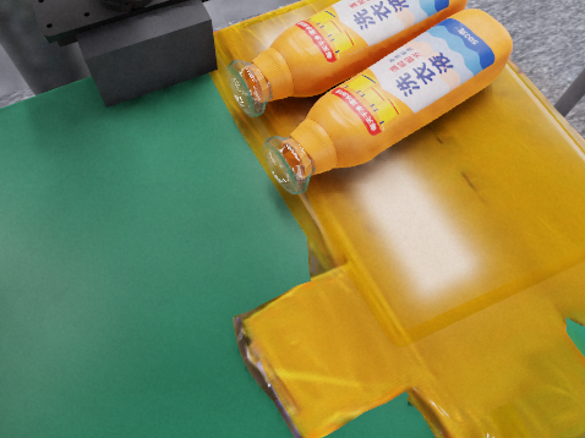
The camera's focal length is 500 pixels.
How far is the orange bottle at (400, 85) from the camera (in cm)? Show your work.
Physical size ≈ 8.2 cm
Endpoints: (383, 58), (424, 124)
Apparent size = √((424 - 383)² + (124 - 58)²) = 78 px
Depth = focal length × physical size / apparent size = 500 × 8.2 / 78 = 52.6 cm
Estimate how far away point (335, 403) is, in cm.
44.1
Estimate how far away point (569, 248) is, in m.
0.500
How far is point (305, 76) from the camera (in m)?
0.536
